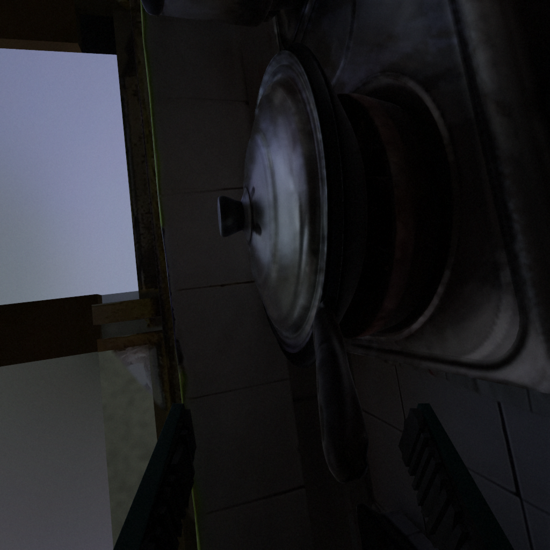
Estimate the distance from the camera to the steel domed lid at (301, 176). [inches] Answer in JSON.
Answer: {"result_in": 8.7}
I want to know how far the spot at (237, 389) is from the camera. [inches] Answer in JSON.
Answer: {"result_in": 17.4}
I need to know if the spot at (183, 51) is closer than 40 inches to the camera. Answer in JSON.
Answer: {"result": true}
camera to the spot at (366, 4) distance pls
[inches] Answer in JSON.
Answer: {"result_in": 10.7}
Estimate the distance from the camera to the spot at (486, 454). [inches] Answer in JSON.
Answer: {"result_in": 11.9}
